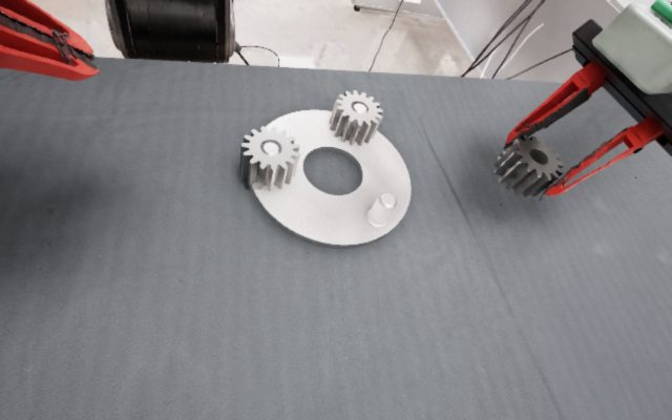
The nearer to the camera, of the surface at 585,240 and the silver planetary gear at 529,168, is the silver planetary gear at 529,168.
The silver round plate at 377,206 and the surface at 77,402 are 209 mm apart.
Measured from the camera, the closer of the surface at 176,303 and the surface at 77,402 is the surface at 77,402.
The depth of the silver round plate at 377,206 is 271 mm.
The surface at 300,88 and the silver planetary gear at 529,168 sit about 216 mm from each other.
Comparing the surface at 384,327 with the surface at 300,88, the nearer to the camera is the surface at 384,327.
